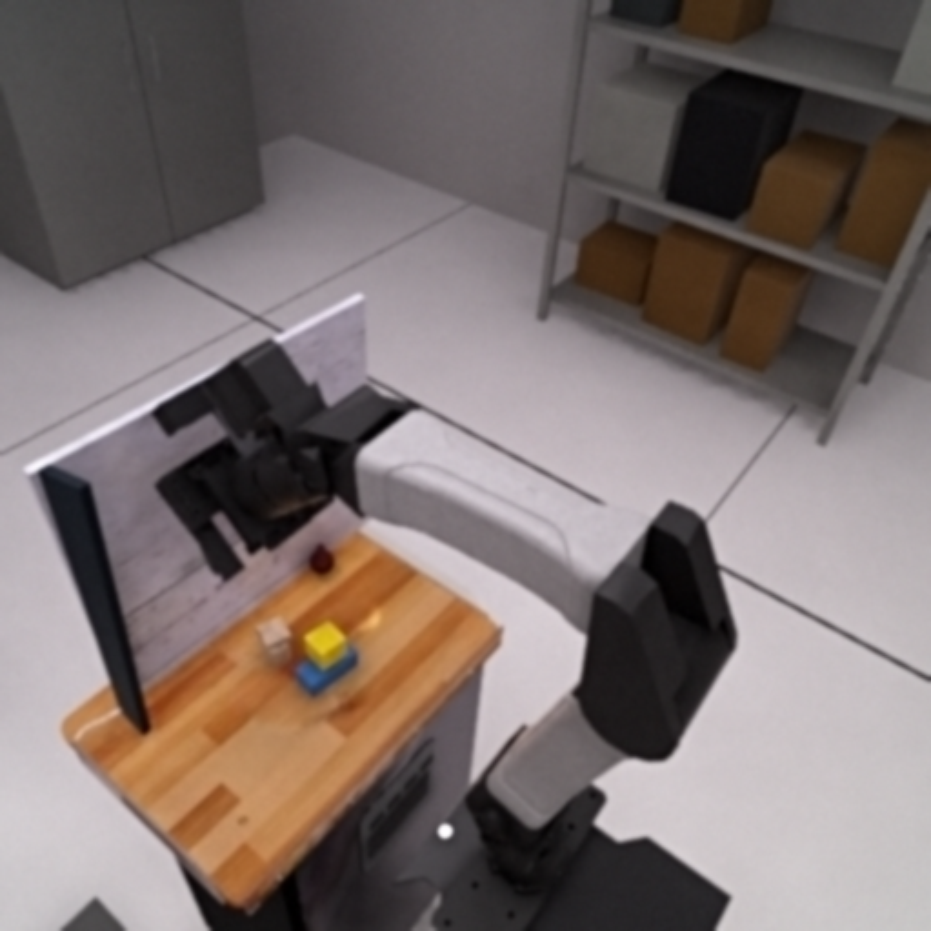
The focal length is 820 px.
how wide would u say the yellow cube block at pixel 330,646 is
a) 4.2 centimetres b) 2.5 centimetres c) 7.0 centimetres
a
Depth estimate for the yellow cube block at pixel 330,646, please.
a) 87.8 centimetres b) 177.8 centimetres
a
